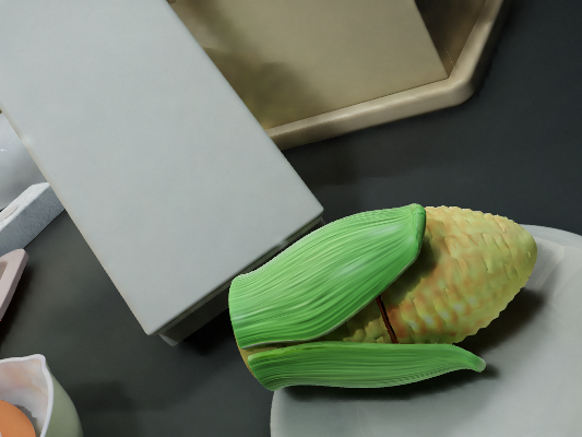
Q1. Compute the depth of the spot at pixel (530, 243) in camera coordinates.
[a] 16cm
[b] 41cm
[c] 26cm
[d] 67cm
A1. [a] 16cm

Q2. What's the range from the camera to the spot at pixel (21, 153)?
[a] 218cm
[b] 104cm
[c] 50cm
[d] 457cm
A2. [c] 50cm

Q3. What's the depth of the toy corn near (377, 364) in this frame?
[a] 15cm
[b] 10cm
[c] 6cm
A3. [a] 15cm

Q4. Checking: how far is the spot at pixel (548, 69) from my camera right now?
[a] 15cm
[b] 27cm
A4. [b] 27cm

Q5. Depth check: which is nearer the camera, the spot at pixel (321, 403) or the spot at pixel (156, 4)?
[a] the spot at pixel (321, 403)
[b] the spot at pixel (156, 4)
A5. [a] the spot at pixel (321, 403)

Q6. From this vantage point, how far off is the spot at pixel (306, 131)?
[a] 33cm
[b] 51cm
A6. [a] 33cm

Q7. Depth of the spot at pixel (139, 139) from the viewer?
[a] 6cm
[b] 22cm
[c] 11cm
A7. [b] 22cm

Q8. How much distance lies between the toy corn near (377, 364) and the spot at pixel (306, 131), point to point?
[a] 19cm
[b] 29cm
A8. [a] 19cm

